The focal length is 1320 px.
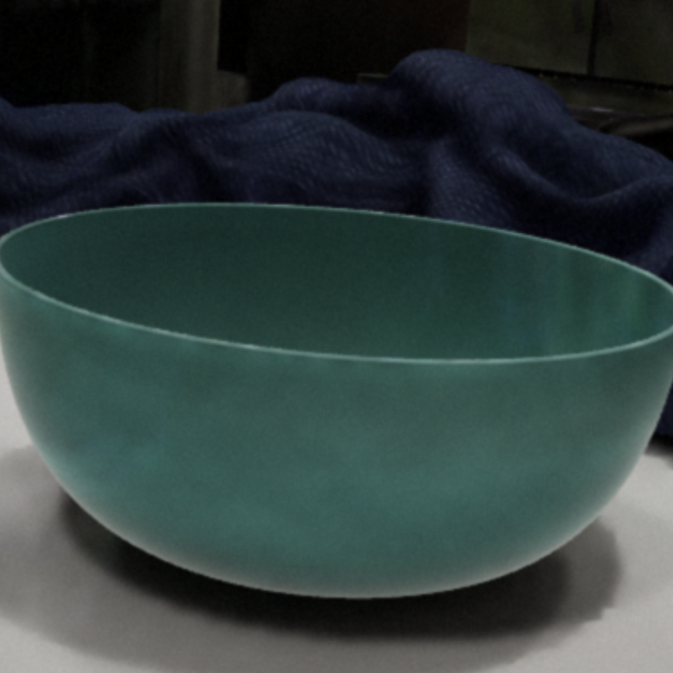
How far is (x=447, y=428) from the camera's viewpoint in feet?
0.830

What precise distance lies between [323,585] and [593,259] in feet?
0.459

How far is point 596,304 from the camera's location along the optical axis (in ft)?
1.204

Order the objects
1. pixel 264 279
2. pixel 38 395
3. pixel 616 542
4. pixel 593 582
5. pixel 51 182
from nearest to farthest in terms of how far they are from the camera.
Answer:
pixel 38 395
pixel 593 582
pixel 616 542
pixel 264 279
pixel 51 182

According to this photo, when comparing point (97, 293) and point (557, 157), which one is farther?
point (557, 157)

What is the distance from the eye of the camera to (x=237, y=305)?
40.4 cm

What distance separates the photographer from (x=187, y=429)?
25.8 centimetres

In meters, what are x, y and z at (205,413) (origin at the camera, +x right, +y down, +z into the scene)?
(-0.025, 0.015, 0.255)

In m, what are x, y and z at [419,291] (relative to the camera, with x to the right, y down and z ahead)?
(0.026, -0.014, 0.406)

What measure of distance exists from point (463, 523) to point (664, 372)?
6.0cm

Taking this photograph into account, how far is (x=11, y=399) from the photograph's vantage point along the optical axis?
0.426 metres

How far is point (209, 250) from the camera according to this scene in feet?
1.310

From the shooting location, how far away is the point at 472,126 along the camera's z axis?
58.7cm

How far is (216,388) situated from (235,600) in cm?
6.7

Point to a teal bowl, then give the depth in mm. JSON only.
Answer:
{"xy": [445, 377], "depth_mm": 249}

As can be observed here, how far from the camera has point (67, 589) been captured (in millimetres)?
298

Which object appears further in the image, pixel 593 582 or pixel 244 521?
pixel 593 582

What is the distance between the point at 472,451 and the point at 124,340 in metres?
0.071
